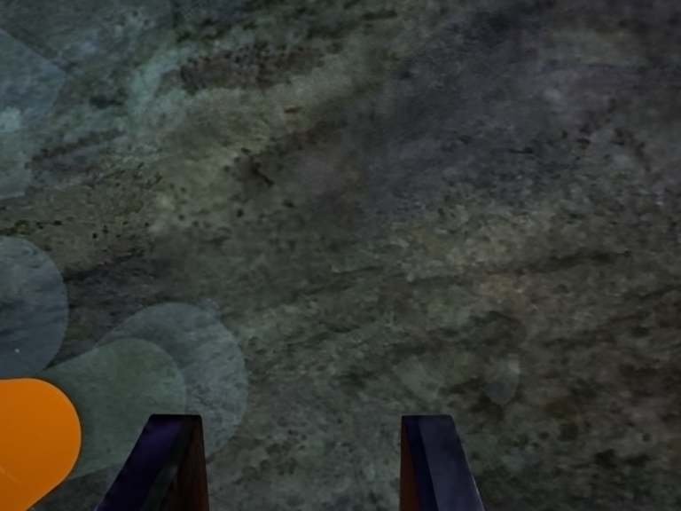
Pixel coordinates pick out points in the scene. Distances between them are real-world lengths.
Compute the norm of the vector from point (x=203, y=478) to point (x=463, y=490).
They're about 3.9 centimeters apart.
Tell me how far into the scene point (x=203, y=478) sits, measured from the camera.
Maybe 8.1 centimeters.
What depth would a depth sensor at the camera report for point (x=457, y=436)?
7.4 centimeters, roughly.
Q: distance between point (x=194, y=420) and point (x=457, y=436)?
Best guess: 3.6 centimeters.
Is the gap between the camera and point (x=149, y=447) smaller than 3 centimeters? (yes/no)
No
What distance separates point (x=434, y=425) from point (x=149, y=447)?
Just about 3.8 centimeters.
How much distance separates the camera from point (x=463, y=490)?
Somewhere near 6.4 centimeters.
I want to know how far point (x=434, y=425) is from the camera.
Its depth is about 7.6 centimeters.
